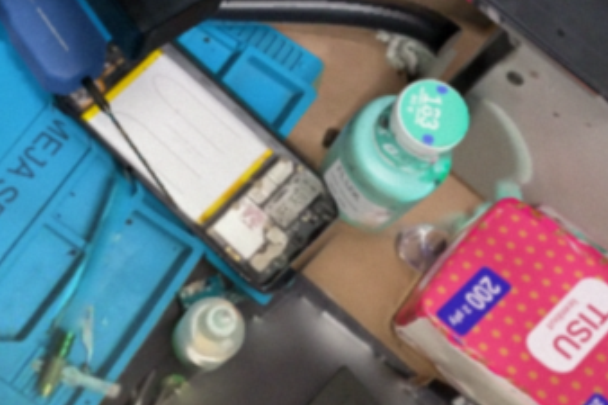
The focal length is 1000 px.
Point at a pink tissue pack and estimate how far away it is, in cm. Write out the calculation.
Pixel: (479, 301)
Endpoints: (471, 399), (588, 243)
Size in the image = sqrt((588 - 471)**2 + (399 - 243)**2) = 195 px
Real size ~ 10.7 cm
Distance from the camera = focal length * real size / size in the image = 1000 * 10.7 / 195 = 54.9 cm
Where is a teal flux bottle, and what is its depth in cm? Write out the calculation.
Pixel: (373, 168)
Endpoints: (340, 132), (414, 206)
Size in the image = sqrt((414 - 340)**2 + (206 - 132)**2) = 105 px
Real size ~ 5.6 cm
Distance from the camera = focal length * real size / size in the image = 1000 * 5.6 / 105 = 53.3 cm
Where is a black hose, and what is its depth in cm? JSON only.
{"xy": [382, 17], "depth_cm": 59.6}
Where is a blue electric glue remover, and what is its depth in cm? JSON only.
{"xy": [47, 17], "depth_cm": 53.3}
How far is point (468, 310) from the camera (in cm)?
52.4
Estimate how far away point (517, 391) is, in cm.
51.3
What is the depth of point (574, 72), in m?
0.44
